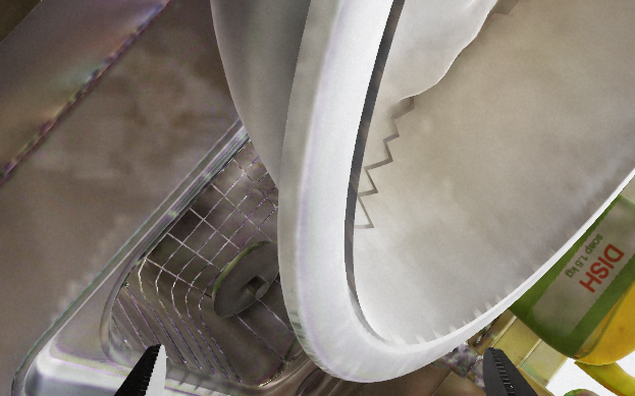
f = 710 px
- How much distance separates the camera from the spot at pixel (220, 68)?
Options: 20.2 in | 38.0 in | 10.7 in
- 10.7 in
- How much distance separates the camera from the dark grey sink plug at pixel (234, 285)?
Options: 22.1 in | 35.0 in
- 22.1 in
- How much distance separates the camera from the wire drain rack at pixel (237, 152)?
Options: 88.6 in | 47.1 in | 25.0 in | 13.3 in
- 13.3 in
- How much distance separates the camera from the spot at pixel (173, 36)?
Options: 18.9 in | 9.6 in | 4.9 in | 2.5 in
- 9.6 in
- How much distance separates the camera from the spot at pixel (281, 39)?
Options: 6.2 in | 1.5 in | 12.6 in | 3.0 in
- 6.2 in
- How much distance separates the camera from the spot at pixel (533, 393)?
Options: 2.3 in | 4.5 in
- 4.5 in
